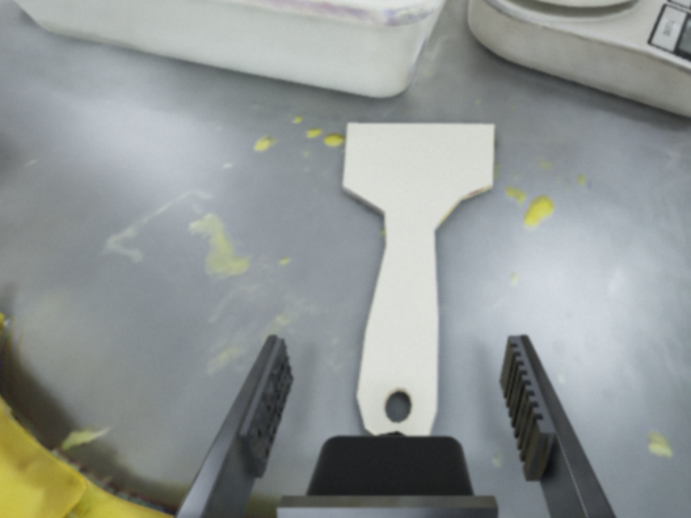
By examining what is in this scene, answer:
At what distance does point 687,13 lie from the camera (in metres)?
0.26

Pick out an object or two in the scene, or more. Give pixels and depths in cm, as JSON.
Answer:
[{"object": "white tray", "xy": [274, 24], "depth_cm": 28.1}, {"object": "white plastic spatula", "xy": [442, 158], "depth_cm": 25.9}]

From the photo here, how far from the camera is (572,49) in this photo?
273mm

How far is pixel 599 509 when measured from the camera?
0.08 metres

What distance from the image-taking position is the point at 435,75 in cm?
31.7

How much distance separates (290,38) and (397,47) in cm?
8.0

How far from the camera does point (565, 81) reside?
0.29 m

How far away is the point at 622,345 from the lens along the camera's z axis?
0.598 feet

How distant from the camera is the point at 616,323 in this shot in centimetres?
18.8

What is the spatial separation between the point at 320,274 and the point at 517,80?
0.23m

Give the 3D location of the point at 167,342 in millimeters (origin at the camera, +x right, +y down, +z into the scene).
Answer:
(-92, 44, 220)

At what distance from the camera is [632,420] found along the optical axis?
0.16m

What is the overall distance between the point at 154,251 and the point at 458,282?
0.604 ft

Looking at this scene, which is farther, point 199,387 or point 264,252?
point 264,252

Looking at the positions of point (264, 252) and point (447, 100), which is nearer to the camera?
point (264, 252)

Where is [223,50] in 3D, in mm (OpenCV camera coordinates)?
(-94, -167, 327)

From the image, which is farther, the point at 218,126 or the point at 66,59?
the point at 66,59

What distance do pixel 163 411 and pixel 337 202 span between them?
0.15 meters
